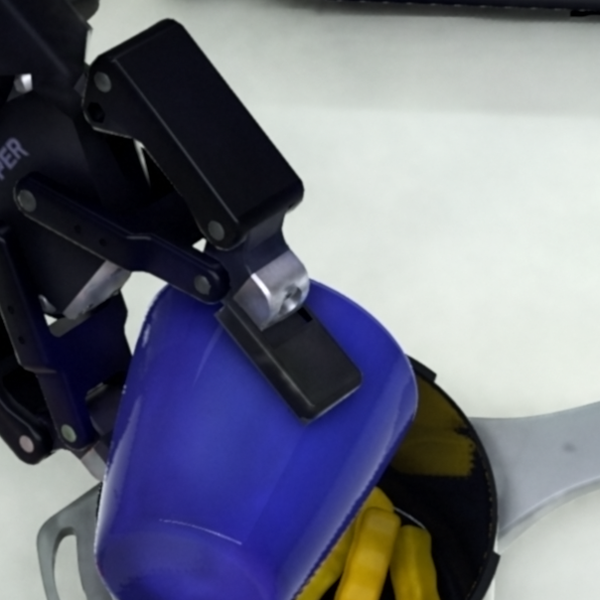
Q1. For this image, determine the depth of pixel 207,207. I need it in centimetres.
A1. approximately 87.3 centimeters

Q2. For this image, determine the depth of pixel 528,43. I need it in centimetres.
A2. approximately 114.8 centimeters

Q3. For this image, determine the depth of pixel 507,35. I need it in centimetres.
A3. approximately 115.0 centimeters

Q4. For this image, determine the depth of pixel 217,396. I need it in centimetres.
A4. approximately 89.0 centimeters

